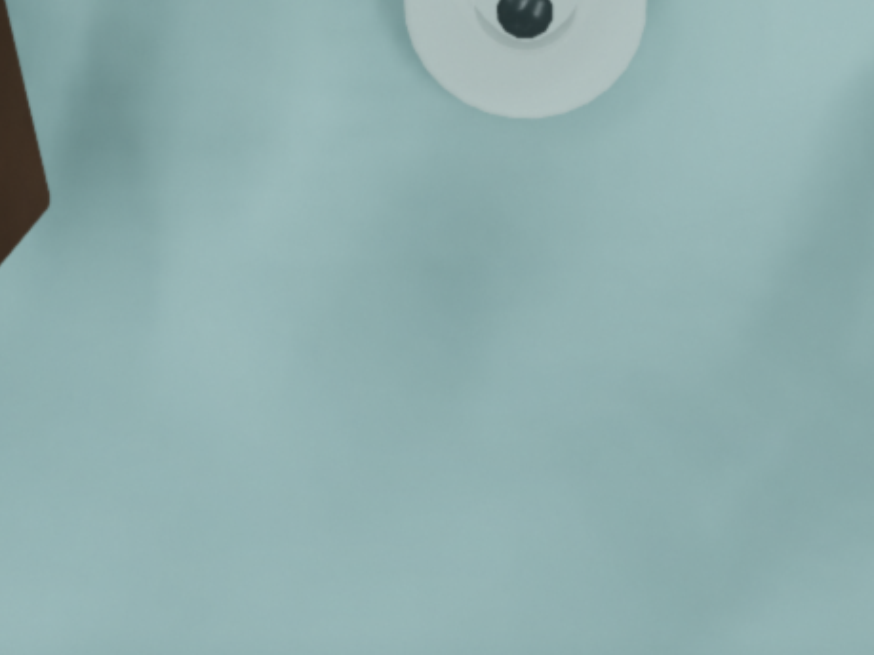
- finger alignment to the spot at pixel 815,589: 4.4 centimetres right / 9.3 centimetres down
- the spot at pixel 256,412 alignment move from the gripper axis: 3.5 centimetres left / 6.1 centimetres down
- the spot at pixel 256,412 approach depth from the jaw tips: 2.6 centimetres
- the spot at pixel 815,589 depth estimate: 16.5 centimetres
